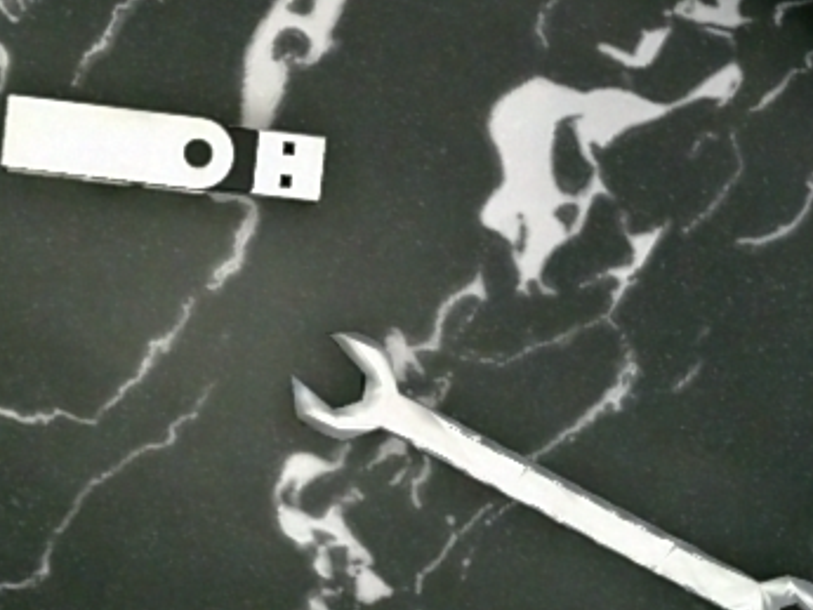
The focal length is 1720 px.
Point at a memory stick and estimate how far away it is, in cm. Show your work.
Location: (220, 149)
Endpoints: (4, 132), (322, 170)
Apparent size = √((322 − 4)² + (170 − 132)²) = 320 px
Actual size ≈ 5.7 cm
Distance = focal length × actual size / apparent size = 1720 × 5.7 / 320 = 30.6 cm
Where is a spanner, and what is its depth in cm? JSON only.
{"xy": [545, 500], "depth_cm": 32.0}
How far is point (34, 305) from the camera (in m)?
0.316
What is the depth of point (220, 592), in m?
0.319
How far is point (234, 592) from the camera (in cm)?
31.9
